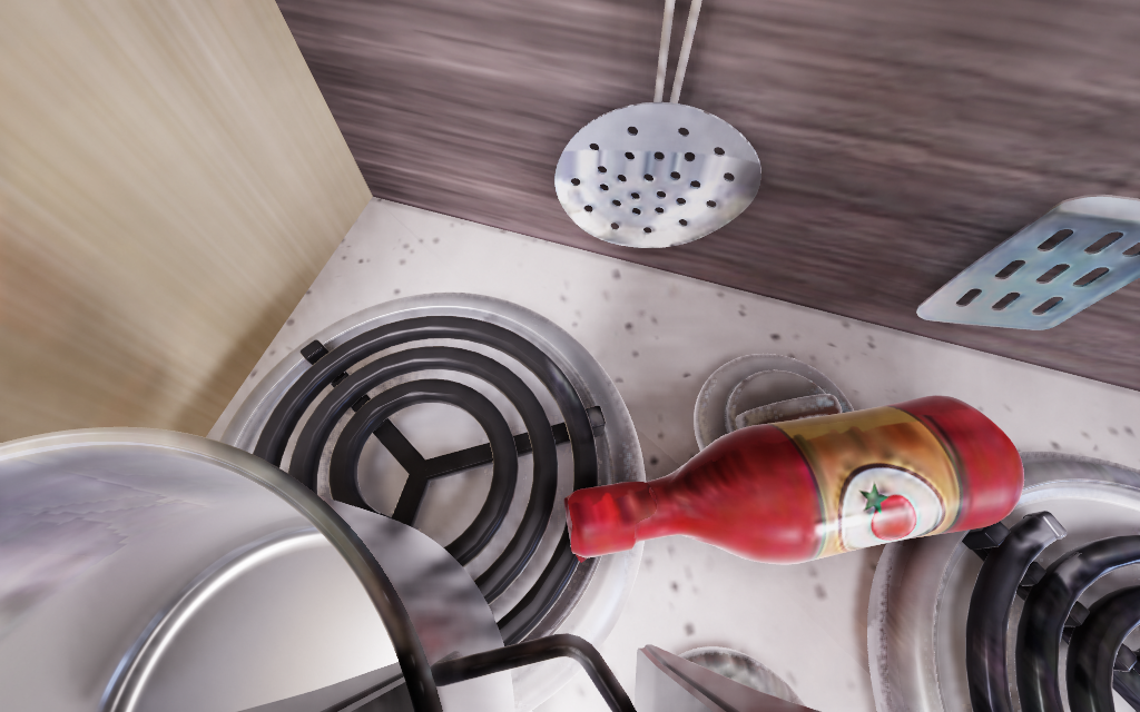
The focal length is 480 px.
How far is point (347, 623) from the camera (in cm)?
10.8
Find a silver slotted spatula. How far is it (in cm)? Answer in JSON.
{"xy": [1090, 209], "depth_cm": 10.6}
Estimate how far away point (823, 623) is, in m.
0.14
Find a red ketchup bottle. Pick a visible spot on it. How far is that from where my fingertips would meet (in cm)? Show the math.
Where the fingertips would meet: pixel (545, 669), depth ≈ 7.9 cm
Red ketchup bottle: pixel (729, 487), depth ≈ 11.7 cm
Forward = object depth − fingertip depth = 11.7 − 7.9 = 3.8 cm
Right of the fingertips ≈ 4.3 cm
Down from the fingertips ≈ -1.9 cm
Total distance = √(forward² + right² + down²) = √(3.8² + 4.3² + (-1.9)²) = 6.0 cm
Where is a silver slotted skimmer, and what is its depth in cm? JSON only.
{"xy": [668, 233], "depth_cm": 15.7}
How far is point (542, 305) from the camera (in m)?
0.18
